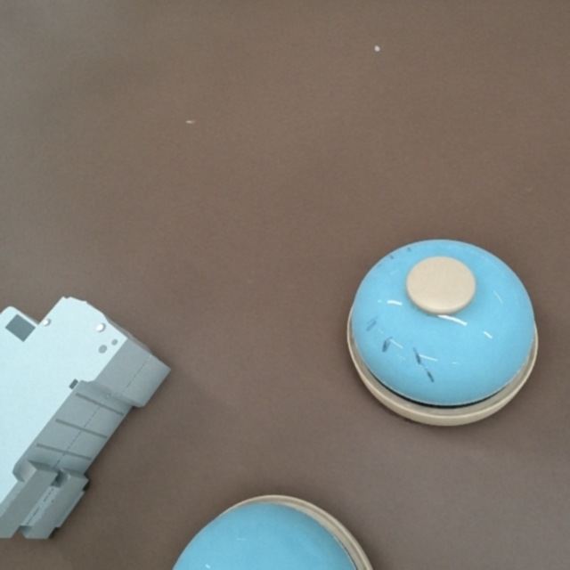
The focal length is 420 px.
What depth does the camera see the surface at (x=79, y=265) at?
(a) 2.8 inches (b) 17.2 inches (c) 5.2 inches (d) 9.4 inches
(d) 9.4 inches
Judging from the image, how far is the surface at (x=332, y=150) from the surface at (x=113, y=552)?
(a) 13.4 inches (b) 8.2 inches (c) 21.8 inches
(b) 8.2 inches
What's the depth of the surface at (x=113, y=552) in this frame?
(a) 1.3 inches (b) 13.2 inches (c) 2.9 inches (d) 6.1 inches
(d) 6.1 inches
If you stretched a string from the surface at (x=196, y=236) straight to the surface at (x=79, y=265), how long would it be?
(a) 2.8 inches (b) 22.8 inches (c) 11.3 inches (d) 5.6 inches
(a) 2.8 inches
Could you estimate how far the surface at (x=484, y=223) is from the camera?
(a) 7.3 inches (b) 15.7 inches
(a) 7.3 inches
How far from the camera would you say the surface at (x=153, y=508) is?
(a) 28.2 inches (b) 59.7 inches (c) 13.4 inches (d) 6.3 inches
(d) 6.3 inches
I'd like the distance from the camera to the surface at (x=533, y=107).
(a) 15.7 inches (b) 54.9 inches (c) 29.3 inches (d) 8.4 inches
(d) 8.4 inches
